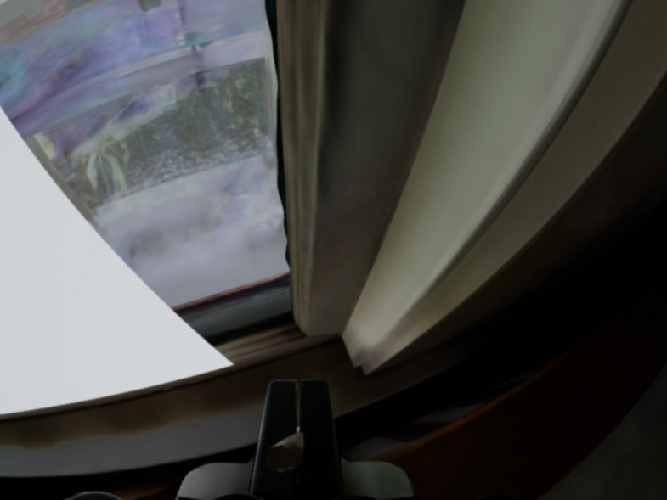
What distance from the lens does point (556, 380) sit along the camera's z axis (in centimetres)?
14.6

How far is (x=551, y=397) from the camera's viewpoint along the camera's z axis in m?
0.141

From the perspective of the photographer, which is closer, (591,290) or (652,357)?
(652,357)

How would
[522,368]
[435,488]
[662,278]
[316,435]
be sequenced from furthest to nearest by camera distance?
[522,368] > [662,278] > [435,488] > [316,435]

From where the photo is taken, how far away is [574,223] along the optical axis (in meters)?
0.099

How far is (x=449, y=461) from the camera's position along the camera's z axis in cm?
12.5

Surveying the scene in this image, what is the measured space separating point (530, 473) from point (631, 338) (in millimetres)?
127

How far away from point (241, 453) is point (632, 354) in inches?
31.42

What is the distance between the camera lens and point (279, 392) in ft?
0.224

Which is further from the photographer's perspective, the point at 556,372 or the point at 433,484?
the point at 556,372

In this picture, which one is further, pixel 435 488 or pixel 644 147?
pixel 435 488

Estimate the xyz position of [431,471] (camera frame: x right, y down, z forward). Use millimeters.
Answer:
(47, 100, 122)

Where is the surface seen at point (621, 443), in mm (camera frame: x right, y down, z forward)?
(314, 201, 213)

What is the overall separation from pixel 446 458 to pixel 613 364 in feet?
0.441

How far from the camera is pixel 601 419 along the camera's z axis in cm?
13.4

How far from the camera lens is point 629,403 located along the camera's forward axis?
13.8 centimetres

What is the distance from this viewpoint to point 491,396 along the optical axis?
30.2cm

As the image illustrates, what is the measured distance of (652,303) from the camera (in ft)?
0.578

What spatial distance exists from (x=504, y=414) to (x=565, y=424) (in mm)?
45

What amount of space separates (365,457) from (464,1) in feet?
1.255

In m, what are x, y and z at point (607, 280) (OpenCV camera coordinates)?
(1.222, 0.129, 1.114)

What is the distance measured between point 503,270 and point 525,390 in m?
0.083

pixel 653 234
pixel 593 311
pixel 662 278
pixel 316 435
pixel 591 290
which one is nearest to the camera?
pixel 316 435
